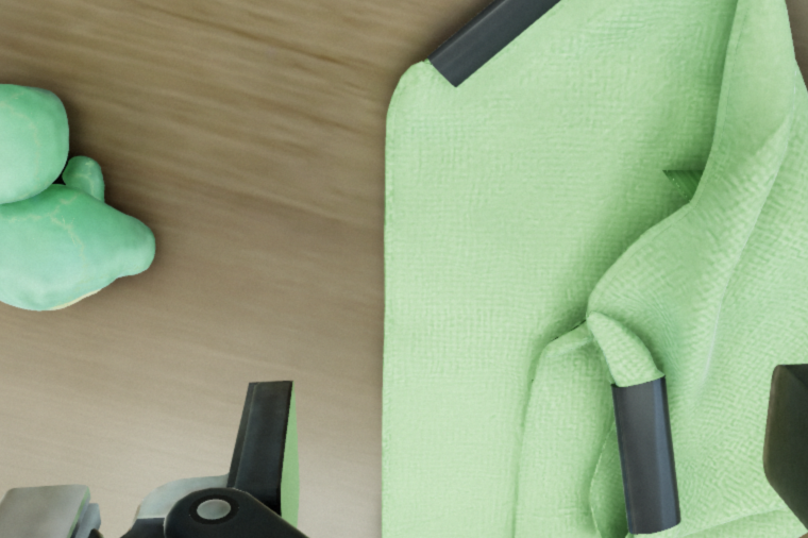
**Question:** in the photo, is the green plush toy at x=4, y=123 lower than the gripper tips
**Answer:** No.

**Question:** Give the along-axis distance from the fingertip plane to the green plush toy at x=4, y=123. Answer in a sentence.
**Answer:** To be level with the green plush toy at x=4, y=123, the gripper must still advance 95 millimetres.

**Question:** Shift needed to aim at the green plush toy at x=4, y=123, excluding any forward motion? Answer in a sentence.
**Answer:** To aim the arm at the green plush toy at x=4, y=123, jog it 119 millimetres left and 33 millimetres up.

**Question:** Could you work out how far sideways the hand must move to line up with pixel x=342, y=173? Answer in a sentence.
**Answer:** With respect to the gripper tips, the lateral displacement of pixel x=342, y=173 is 31 millimetres left.

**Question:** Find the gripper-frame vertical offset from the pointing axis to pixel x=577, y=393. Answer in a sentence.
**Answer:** The up/down offset of pixel x=577, y=393 from the tool axis, in the end effector's frame, is 57 millimetres down.

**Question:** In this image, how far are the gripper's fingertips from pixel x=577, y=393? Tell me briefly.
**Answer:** Distance from the fingertips to pixel x=577, y=393: 140 millimetres.

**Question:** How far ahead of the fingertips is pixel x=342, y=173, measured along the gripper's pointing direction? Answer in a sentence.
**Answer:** Only counting the approach direction, pixel x=342, y=173 is forward of the fingertip plane by 121 millimetres.

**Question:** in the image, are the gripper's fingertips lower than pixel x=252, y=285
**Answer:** Yes.

